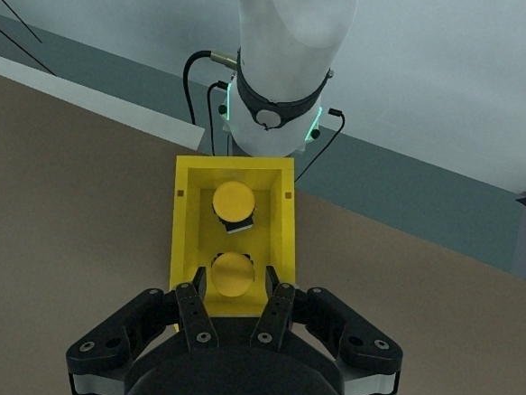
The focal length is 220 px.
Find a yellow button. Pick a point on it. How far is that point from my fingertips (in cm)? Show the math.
Where the fingertips would meet: at (235, 275), depth ≈ 19.3 cm
Yellow button: at (227, 273), depth ≈ 19.6 cm
Forward = object depth − fingertip depth = 19.6 − 19.3 = 0.3 cm
Right of the fingertips ≈ -0.7 cm
Down from the fingertips ≈ -0.1 cm
Straight-line distance = √(forward² + right² + down²) = √(0.3² + (-0.7)² + (-0.1)²) = 0.8 cm
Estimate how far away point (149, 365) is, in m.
0.085
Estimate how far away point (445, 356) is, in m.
0.261
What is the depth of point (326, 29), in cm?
18.9
